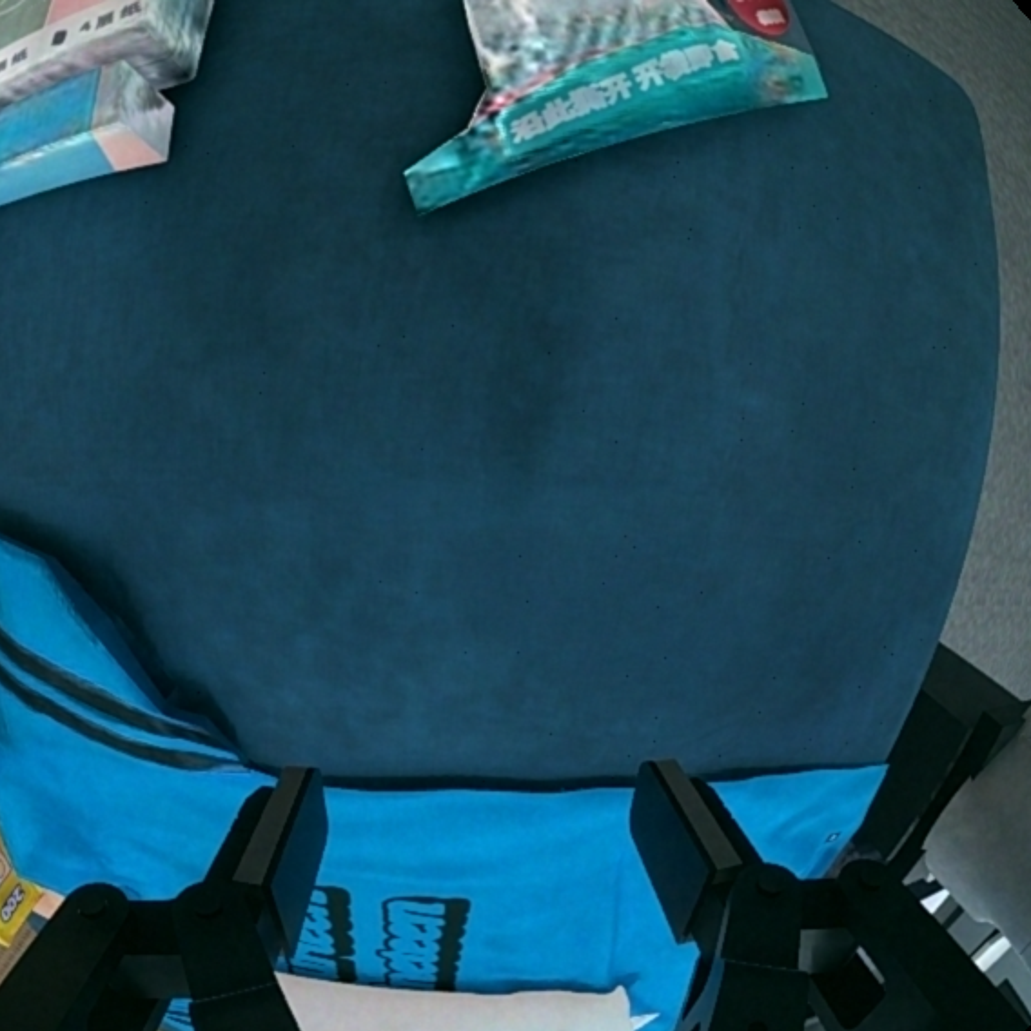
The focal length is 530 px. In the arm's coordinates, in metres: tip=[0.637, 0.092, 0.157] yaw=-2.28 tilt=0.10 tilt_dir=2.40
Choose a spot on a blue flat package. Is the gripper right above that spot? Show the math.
Blue flat package: at (8, 142)
Going straight down, the gripper lands at: (468, 611)
Error right in the image ≈ -0.168 m
Error up in the image ≈ 0.190 m
Image right, in the arm's axes = (cos(yaw), sin(yaw)) = (cos(-2.28), sin(-2.28)) = (-0.651, -0.759)
Image up, in the arm's axes = (-sin(yaw), cos(yaw)) = (0.759, -0.651)
Move = error right × image right + error up × image up = -0.168 × (-0.651, -0.759) + 0.190 × (0.759, -0.651) = (0.254, 0.004) m
New position = tip + move = (0.637, 0.092) + (0.254, 0.004) = (0.891, 0.096) m
Distance to move = √(0.254² + 0.004²) = 0.254 m
Lined up (within 0.02 m)? 0.254 ≥ 0.02, so no
